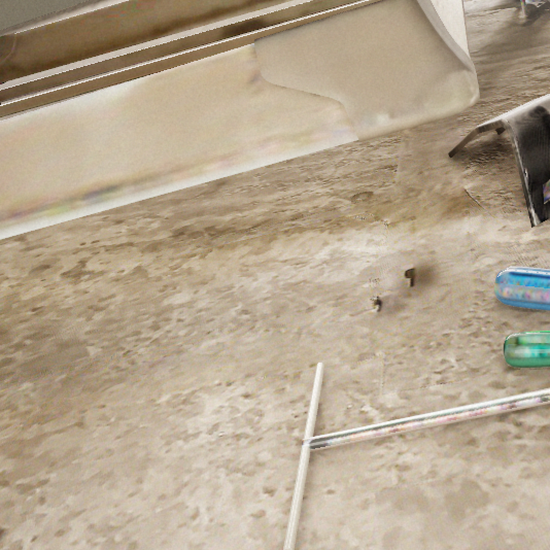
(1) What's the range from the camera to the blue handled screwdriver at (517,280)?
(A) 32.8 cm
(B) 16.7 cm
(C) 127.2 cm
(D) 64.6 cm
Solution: D
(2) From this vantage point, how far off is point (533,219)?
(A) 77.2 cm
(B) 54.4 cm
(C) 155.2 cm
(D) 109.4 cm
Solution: A
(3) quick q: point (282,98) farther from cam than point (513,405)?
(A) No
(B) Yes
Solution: B
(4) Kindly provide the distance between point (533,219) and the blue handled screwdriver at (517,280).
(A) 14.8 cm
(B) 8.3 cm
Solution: A
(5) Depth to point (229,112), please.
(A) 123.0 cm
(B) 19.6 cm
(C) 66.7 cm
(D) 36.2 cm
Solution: C
